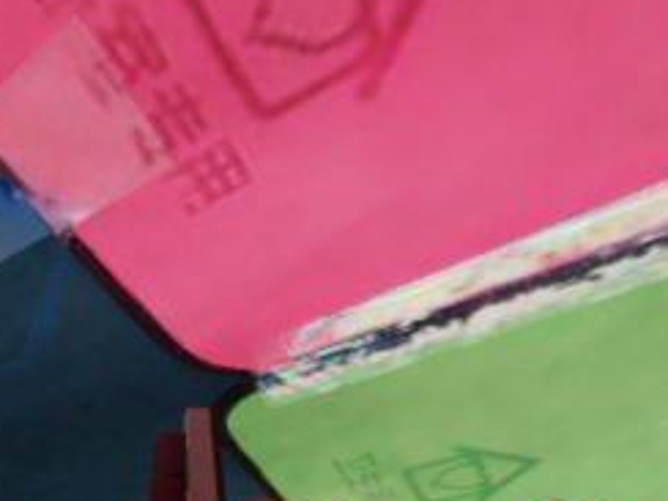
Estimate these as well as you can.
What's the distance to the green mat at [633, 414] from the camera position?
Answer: about 363 mm
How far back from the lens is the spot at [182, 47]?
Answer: about 182 mm
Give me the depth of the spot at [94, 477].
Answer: about 323 mm
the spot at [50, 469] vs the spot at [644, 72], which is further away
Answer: the spot at [50, 469]
